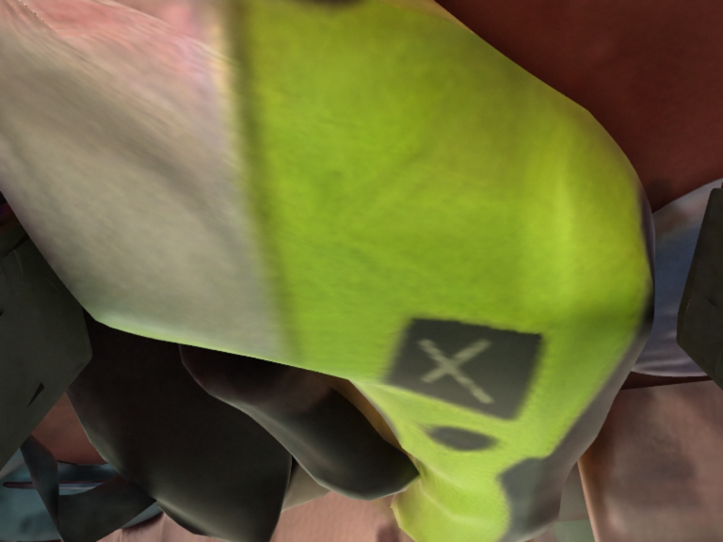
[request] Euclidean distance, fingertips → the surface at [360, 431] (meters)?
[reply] 0.052
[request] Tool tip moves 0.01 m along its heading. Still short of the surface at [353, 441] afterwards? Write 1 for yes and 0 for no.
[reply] 1
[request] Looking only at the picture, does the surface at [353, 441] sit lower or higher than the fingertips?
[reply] lower
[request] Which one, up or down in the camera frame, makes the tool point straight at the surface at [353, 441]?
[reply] down
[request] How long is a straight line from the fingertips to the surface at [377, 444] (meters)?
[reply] 0.060
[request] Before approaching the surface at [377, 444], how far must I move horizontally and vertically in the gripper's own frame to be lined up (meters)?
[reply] right: 0.001 and down: 0.054
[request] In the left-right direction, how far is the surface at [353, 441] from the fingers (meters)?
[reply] left: 0.005
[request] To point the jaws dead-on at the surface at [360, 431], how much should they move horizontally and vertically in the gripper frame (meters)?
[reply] left: 0.003 and down: 0.047
